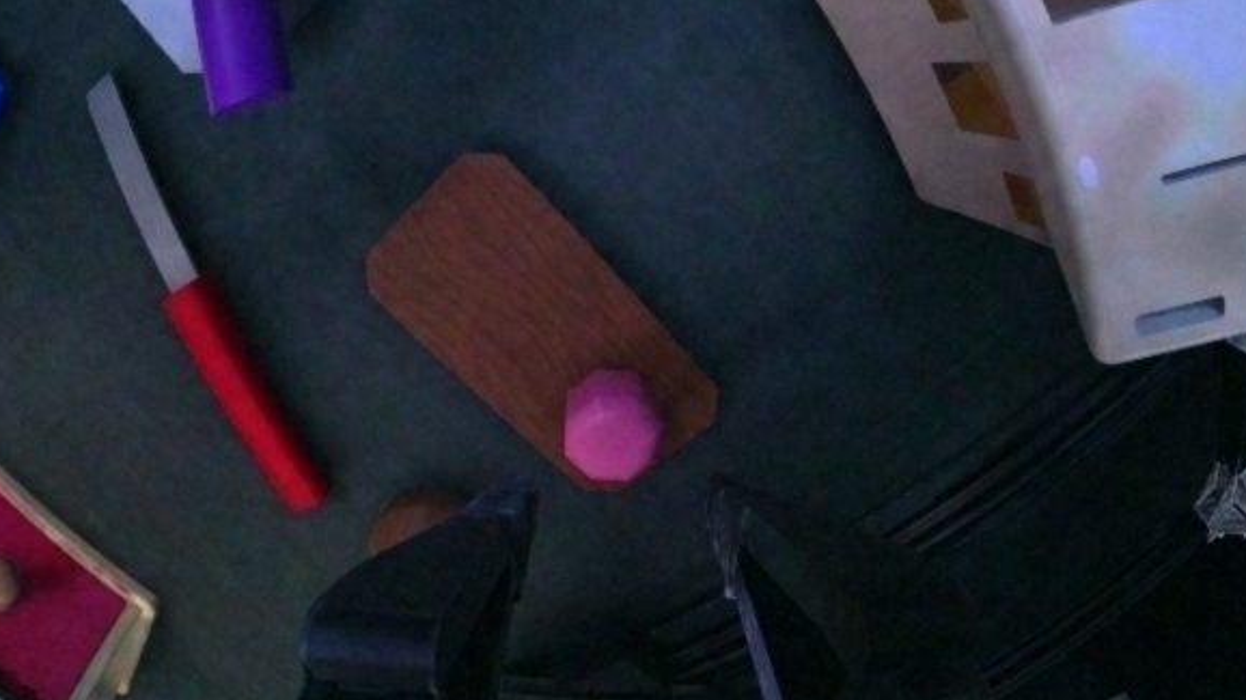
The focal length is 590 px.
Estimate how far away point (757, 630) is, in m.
0.111
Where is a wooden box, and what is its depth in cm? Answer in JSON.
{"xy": [57, 660], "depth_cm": 17.7}
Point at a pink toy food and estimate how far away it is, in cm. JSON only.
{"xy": [628, 412], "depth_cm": 15.4}
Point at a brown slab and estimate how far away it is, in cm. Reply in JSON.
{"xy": [540, 334], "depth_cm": 16.8}
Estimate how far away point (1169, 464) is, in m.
0.212
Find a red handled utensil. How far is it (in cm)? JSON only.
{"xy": [307, 472], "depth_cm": 18.4}
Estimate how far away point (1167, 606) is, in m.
0.224
